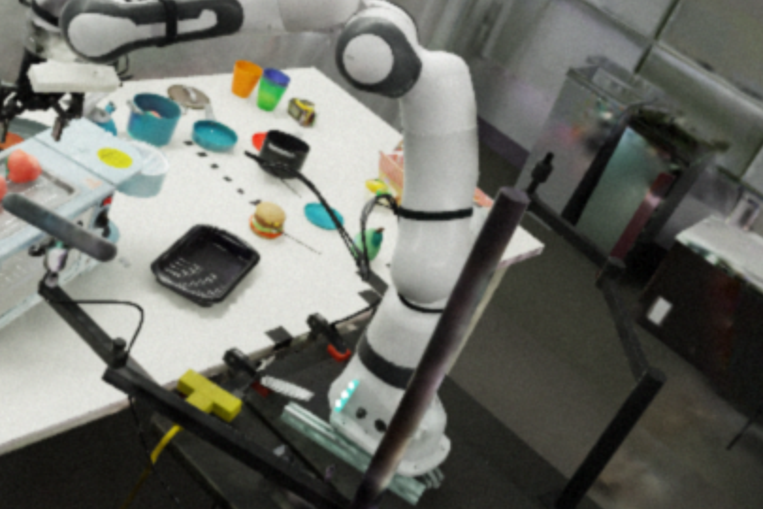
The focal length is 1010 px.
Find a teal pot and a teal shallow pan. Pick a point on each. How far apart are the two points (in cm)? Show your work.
Teal pot: at (142, 131), depth ~ 226.4 cm
Teal shallow pan: at (204, 136), depth ~ 241.5 cm
Difference in the image plane ~ 11.9 cm
Depth difference = 241.5 - 226.4 = 15.1 cm
Distance = sqrt(difference in the image plane**2 + depth difference**2) = sqrt(11.9**2 + 15.1**2) = 19.2 cm
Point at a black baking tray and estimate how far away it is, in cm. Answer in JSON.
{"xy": [198, 249], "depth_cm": 202.4}
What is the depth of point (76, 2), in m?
1.39
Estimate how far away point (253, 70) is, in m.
2.69
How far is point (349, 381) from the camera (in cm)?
162.5
